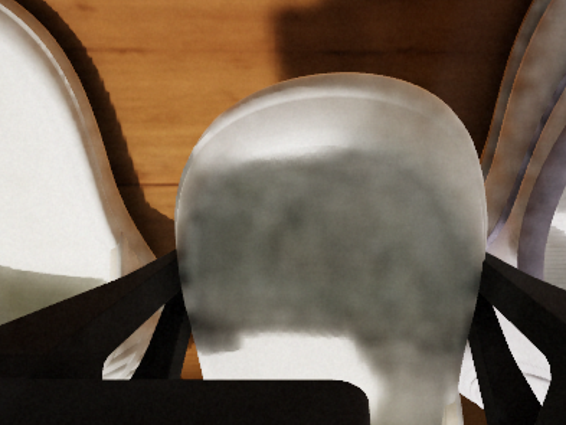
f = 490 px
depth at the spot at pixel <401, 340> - 0.15 m
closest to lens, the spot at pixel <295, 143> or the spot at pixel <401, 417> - the spot at pixel <295, 143>
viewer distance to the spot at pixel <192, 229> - 0.12 m
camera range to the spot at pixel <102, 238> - 0.23 m
